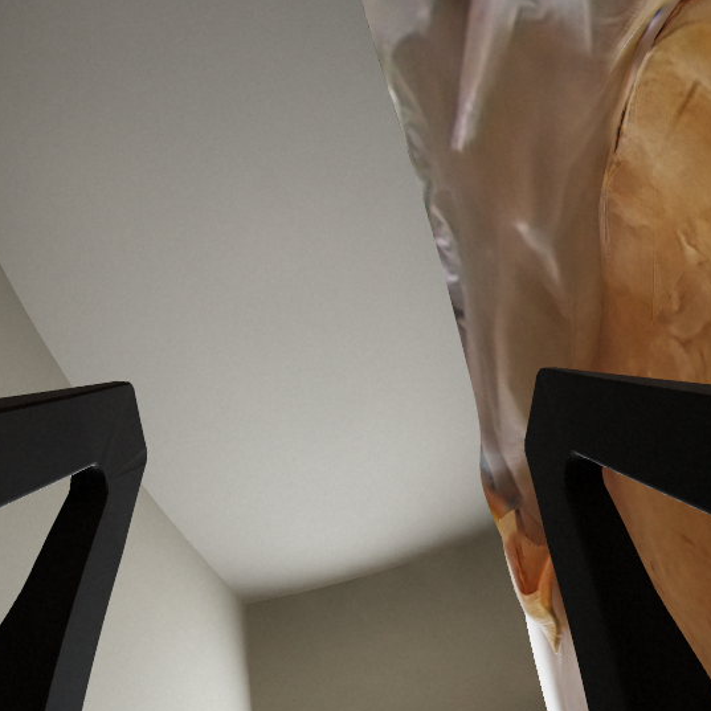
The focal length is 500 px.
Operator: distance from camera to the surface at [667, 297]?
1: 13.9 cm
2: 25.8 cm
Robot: 2
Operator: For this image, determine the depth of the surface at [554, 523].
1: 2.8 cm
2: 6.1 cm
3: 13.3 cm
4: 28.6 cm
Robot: 2
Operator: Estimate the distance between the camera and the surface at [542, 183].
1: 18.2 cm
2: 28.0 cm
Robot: 2
